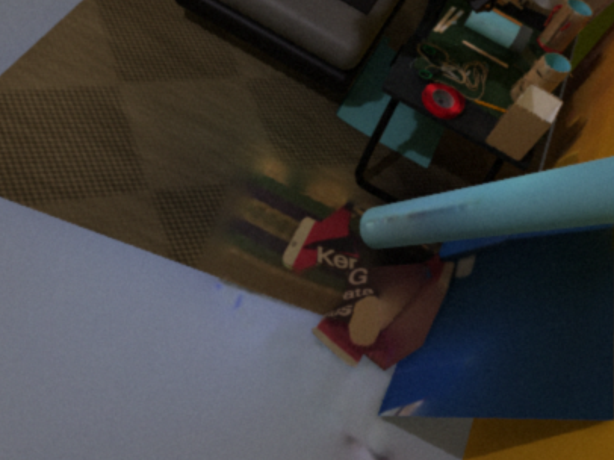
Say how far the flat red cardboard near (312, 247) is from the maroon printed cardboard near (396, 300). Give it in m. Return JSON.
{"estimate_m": 0.22}
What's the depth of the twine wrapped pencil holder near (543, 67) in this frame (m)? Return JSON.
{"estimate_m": 1.35}
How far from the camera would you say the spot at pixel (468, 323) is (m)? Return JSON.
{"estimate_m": 1.18}
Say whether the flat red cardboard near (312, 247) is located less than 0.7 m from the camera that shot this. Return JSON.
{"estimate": false}
